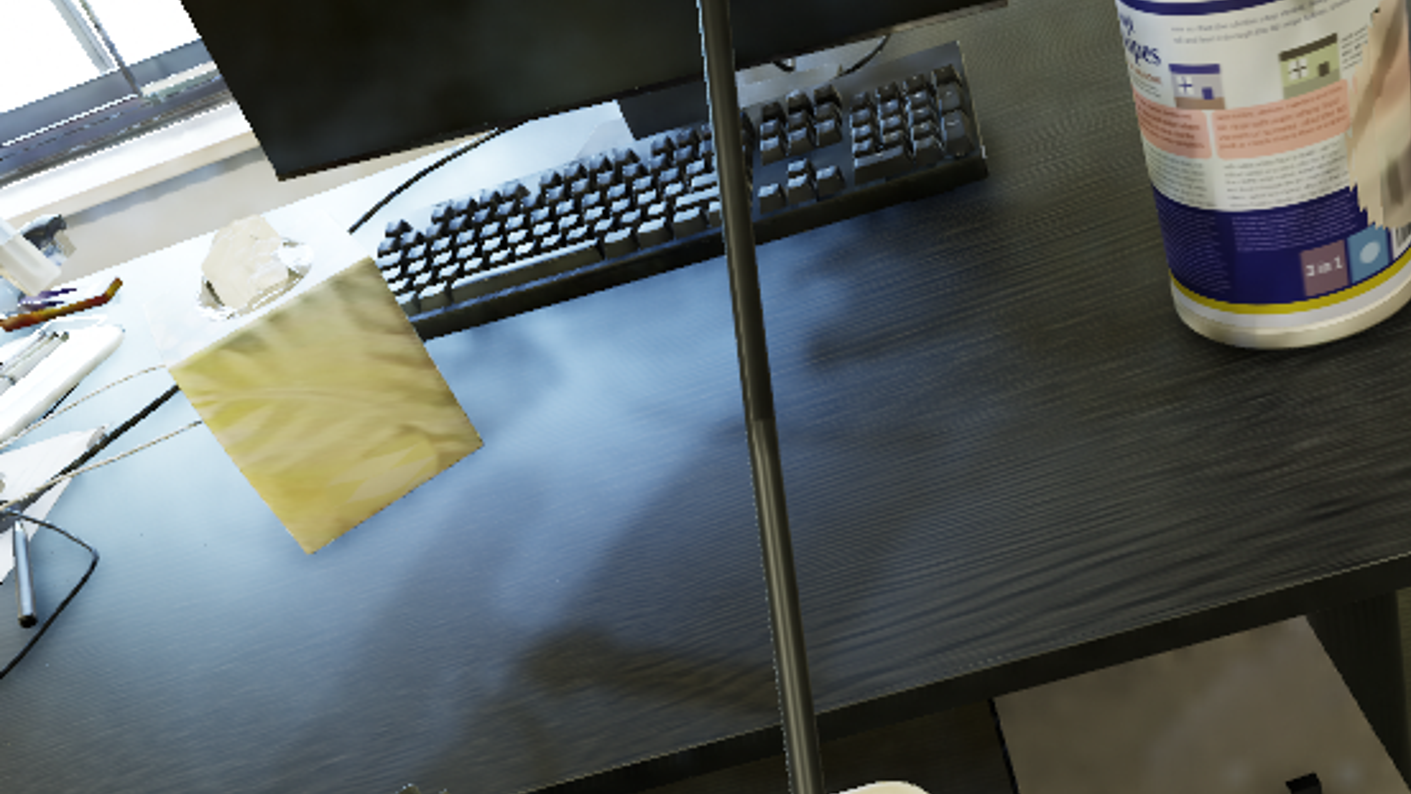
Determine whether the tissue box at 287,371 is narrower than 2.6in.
no
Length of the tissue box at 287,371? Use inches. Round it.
7in
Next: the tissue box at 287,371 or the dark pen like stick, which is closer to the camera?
the tissue box
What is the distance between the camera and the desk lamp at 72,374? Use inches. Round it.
40in
